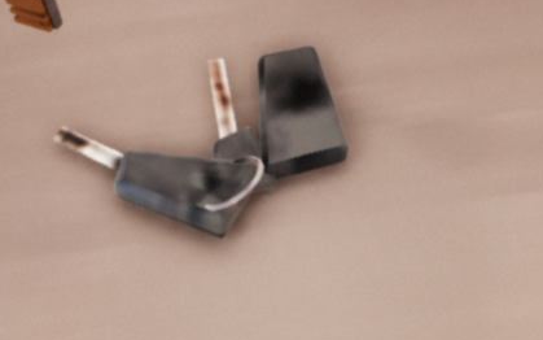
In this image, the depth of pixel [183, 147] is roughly 38.9 cm.
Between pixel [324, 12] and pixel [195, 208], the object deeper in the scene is pixel [324, 12].
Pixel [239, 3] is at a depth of 42.9 cm.
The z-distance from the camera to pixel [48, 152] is 38.8 cm.
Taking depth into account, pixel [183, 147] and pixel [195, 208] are 4.0 cm apart.
